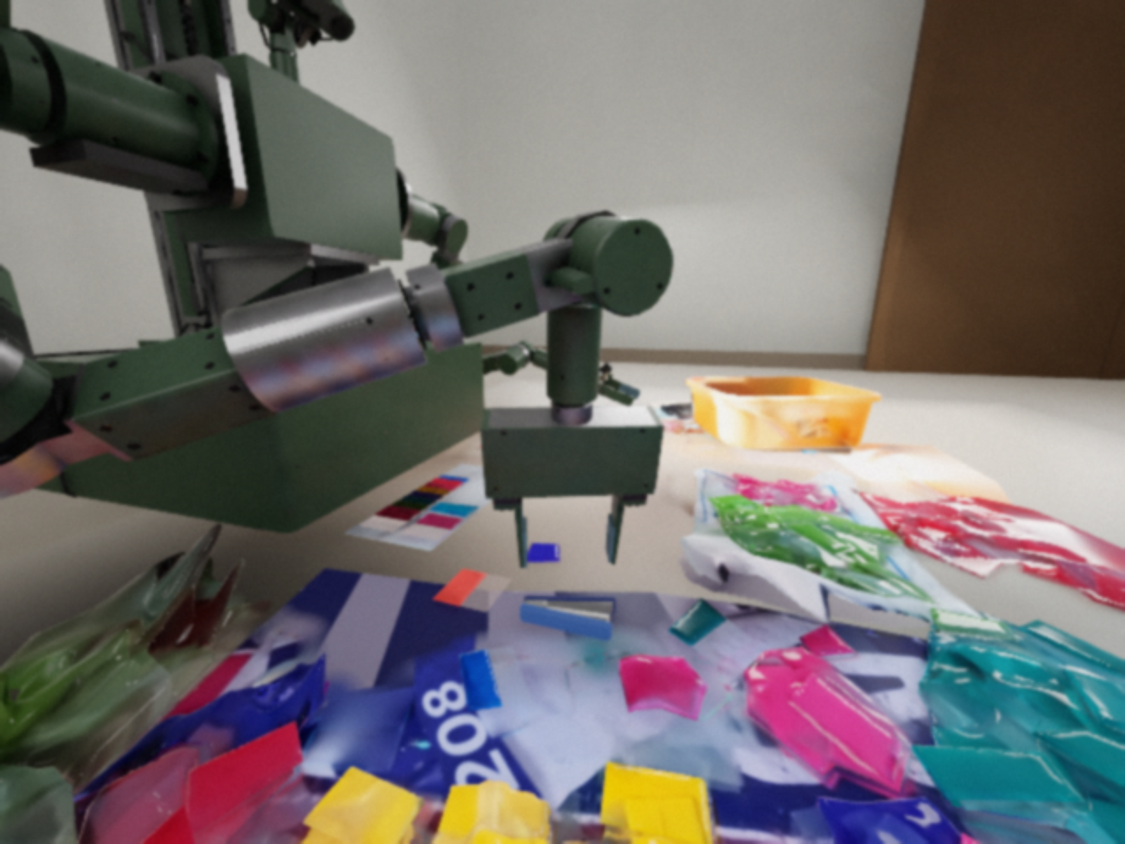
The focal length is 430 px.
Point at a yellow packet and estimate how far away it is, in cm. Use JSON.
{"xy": [635, 788], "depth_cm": 27.7}
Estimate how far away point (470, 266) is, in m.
0.260
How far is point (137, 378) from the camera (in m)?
0.219
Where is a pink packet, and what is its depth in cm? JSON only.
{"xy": [681, 695], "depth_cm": 34.5}
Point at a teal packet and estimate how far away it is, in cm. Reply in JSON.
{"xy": [1104, 755], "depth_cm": 27.9}
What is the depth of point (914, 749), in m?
0.304
